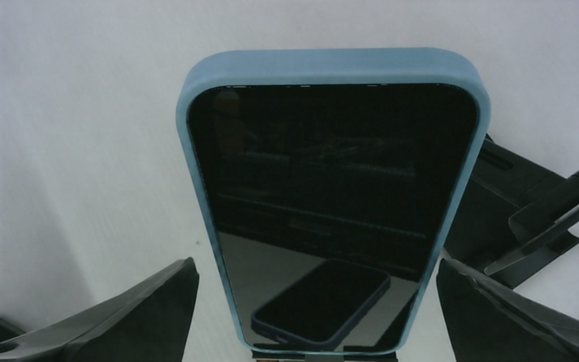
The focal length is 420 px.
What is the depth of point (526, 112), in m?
0.294
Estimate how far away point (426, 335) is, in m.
0.269
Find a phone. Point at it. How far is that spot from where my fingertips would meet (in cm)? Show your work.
Where the fingertips would meet: at (313, 254), depth ~ 14.2 cm
Phone: at (289, 149), depth ~ 10.7 cm
Forward = object depth - fingertip depth = 10.7 - 14.2 = -3.5 cm
Right of the fingertips ~ -0.8 cm
Down from the fingertips ~ -3.3 cm
Distance = sqrt(forward**2 + right**2 + down**2) = sqrt((-3.5)**2 + (-0.8)**2 + (-3.3)**2) = 4.9 cm
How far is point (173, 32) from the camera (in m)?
0.313
